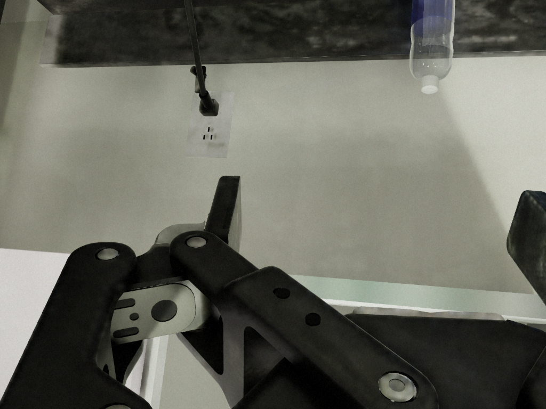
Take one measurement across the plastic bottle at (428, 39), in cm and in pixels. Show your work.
True size ≈ 5.4 cm
Edges: (411, 39), (452, 41)
Size in the image = √((452 − 411)² + (41 − 39)²) = 41 px
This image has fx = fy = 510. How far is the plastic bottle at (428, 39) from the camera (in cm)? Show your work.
Depth = focal length × true size / size in the image = 510 × 5.4 / 41 = 67.2 cm
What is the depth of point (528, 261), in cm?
14.8
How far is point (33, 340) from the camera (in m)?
0.085
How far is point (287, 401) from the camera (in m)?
0.079
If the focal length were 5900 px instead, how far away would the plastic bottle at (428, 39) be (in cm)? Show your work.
Depth = focal length × true size / size in the image = 5900 × 5.4 / 41 = 777.1 cm
